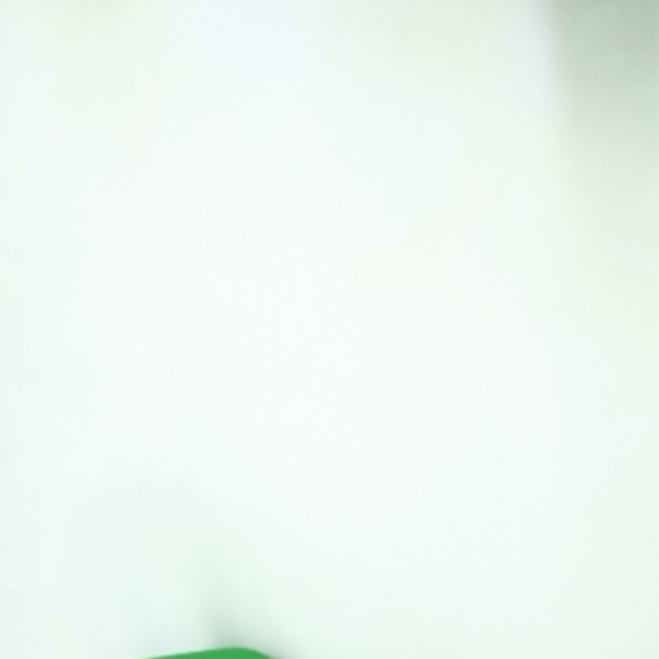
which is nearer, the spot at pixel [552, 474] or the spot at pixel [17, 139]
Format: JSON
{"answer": "spot at pixel [552, 474]"}
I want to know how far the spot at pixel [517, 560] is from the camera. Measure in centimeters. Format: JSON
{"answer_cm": 32.8}
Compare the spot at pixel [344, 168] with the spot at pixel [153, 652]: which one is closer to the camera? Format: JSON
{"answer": "spot at pixel [344, 168]"}
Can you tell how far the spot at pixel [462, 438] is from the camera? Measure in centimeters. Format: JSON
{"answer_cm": 33.2}
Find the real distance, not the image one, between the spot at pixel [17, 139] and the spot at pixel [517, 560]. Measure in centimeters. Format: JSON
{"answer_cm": 19.8}
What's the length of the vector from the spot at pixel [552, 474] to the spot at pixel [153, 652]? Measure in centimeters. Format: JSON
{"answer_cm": 15.5}
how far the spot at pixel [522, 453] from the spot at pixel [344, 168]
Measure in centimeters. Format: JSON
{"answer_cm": 8.1}
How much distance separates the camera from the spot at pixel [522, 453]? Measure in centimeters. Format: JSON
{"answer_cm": 32.3}
